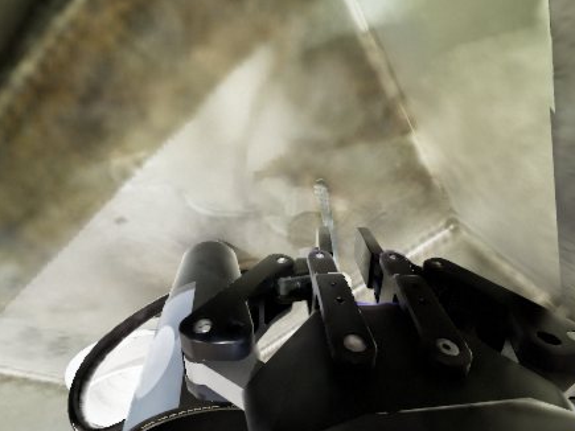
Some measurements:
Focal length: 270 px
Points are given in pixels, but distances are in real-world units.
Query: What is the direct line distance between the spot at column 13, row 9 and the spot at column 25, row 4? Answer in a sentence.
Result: My estimate is 8 millimeters.
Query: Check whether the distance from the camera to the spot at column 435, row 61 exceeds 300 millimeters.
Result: No
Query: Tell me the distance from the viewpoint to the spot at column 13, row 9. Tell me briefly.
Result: About 133 millimeters.
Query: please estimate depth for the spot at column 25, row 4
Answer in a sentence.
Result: It's about 137 millimeters away.
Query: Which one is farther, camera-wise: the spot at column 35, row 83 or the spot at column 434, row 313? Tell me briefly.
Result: The spot at column 35, row 83, I'd say.
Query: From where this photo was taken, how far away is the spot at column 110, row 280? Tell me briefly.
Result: Roughly 278 millimeters from the viewpoint.
